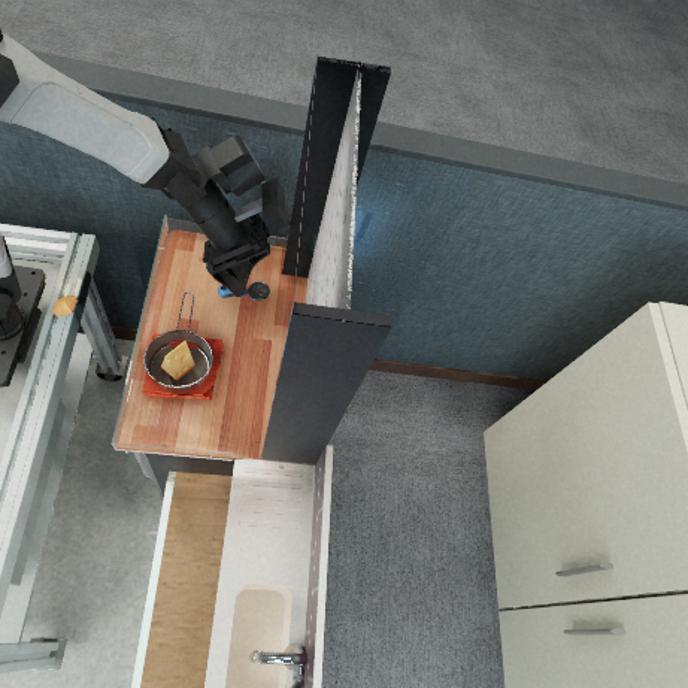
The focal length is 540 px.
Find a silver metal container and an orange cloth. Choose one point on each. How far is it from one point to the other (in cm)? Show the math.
Silver metal container: at (188, 384), depth ~ 80.0 cm
Orange cloth: at (203, 388), depth ~ 82.4 cm
Difference in the image plane ~ 1.7 cm
Depth difference = 82.4 - 80.0 = 2.4 cm
Distance = sqrt(difference in the image plane**2 + depth difference**2) = sqrt(1.7**2 + 2.4**2) = 2.9 cm
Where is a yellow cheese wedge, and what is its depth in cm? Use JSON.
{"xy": [179, 364], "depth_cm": 81.4}
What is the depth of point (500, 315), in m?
1.30
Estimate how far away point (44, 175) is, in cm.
94.4
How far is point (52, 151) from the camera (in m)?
0.90
